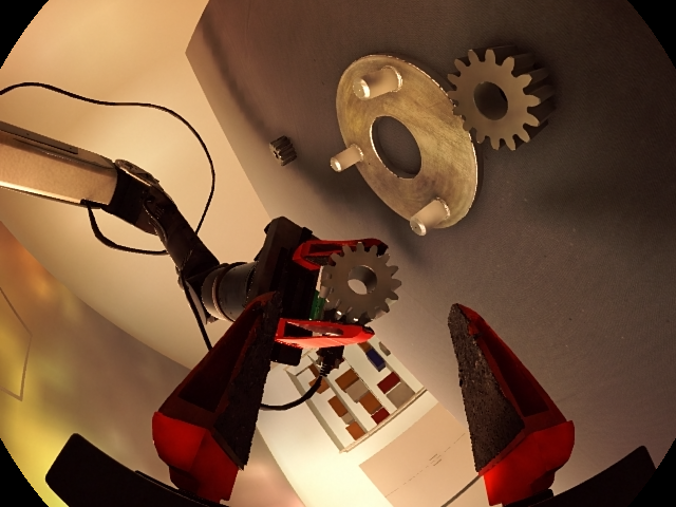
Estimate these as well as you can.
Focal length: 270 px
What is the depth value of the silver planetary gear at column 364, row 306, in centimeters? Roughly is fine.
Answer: The silver planetary gear at column 364, row 306 sits about 13 cm away.
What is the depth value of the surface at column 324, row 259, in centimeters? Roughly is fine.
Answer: The surface at column 324, row 259 sits about 18 cm away.
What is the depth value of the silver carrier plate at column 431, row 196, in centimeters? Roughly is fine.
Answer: The silver carrier plate at column 431, row 196 sits about 18 cm away.
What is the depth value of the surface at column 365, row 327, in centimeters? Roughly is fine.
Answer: The surface at column 365, row 327 sits about 13 cm away.
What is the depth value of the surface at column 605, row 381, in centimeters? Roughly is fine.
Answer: The surface at column 605, row 381 sits about 10 cm away.
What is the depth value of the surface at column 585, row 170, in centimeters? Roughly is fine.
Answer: The surface at column 585, row 170 sits about 8 cm away.
